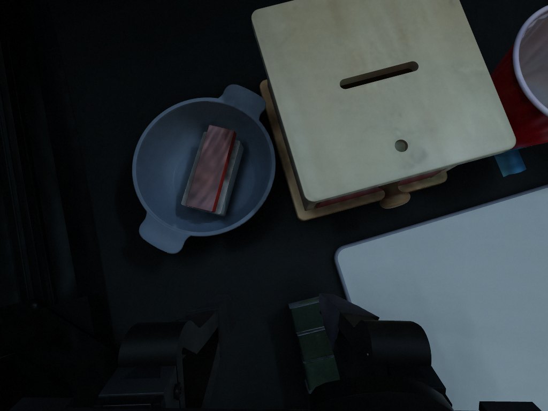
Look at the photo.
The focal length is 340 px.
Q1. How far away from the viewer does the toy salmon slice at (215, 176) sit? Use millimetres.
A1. 300

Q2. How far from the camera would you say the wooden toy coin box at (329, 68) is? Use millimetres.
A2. 243

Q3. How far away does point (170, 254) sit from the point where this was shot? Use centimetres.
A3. 32.7

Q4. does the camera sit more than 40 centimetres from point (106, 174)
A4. Nope.

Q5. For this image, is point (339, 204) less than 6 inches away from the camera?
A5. Nope.

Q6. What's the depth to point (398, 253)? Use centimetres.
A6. 31.9

